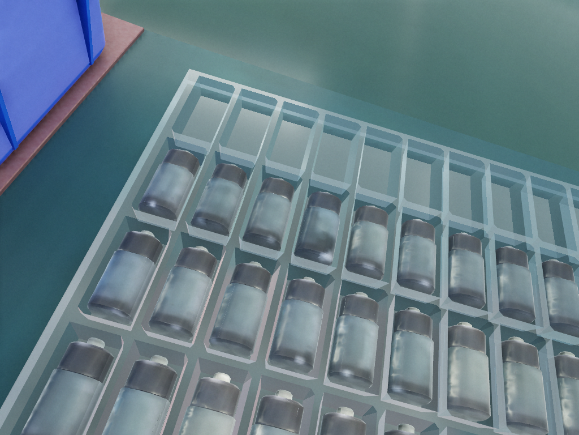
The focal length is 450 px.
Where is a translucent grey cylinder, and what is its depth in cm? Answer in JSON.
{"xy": [234, 331], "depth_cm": 11.7}
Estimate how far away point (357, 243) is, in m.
0.140
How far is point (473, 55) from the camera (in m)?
0.234
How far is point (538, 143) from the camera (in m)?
0.205
